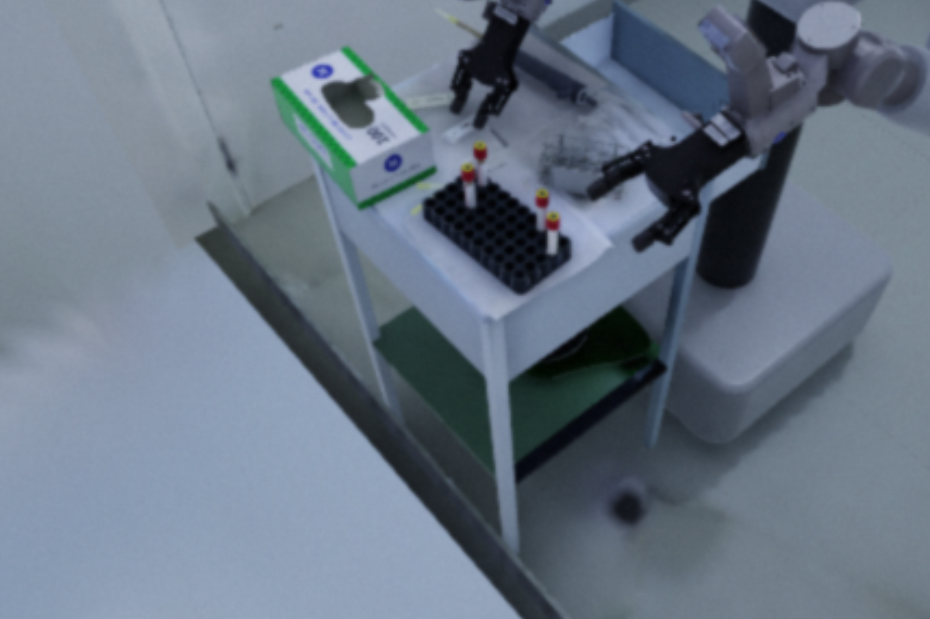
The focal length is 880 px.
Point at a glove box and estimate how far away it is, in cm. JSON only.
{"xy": [359, 148], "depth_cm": 107.8}
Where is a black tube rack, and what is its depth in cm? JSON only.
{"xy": [516, 253], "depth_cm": 105.7}
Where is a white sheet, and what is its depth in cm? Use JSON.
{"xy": [466, 266], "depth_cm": 107.7}
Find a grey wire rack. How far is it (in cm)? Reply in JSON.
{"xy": [563, 172], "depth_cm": 111.2}
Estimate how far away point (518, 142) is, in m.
1.19
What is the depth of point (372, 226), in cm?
120.4
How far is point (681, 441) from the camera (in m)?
1.86
